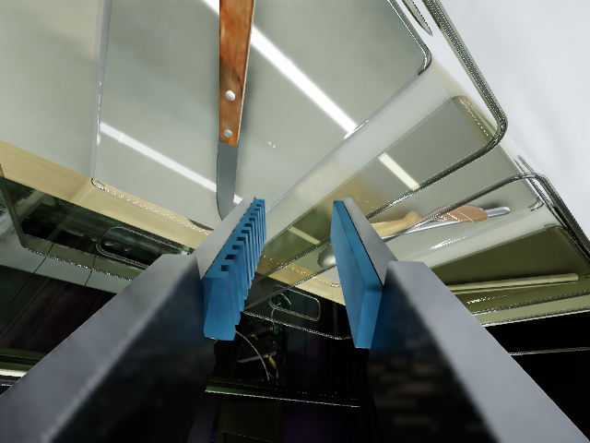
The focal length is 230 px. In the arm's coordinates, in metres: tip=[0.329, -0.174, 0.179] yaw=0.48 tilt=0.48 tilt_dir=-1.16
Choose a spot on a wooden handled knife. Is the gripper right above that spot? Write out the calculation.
Wooden handled knife: pixel (232, 72)
Going straight down, the gripper lands at: (307, 105)
Gap right in the image ≈ -0.042 m
Gap up in the image ≈ 0.021 m
Image right, in the arm's axes = (cos(yaw), sin(yaw)) = (cos(0.48), sin(0.48)) = (0.887, 0.462)
Image up, in the arm's axes = (-sin(yaw), cos(yaw)) = (-0.462, 0.887)
Move = gap right × image right + gap up × image up = -0.042 × (0.887, 0.462) + 0.021 × (-0.462, 0.887) = (-0.047, -0.001) m
New position = tip + move = (0.329, -0.174) + (-0.047, -0.001) = (0.282, -0.175) m
Length of the move = √((-0.047)² + (-0.001)²) = 0.047 m
Lined up (within 0.02 m)? 0.047 ≥ 0.02, so no
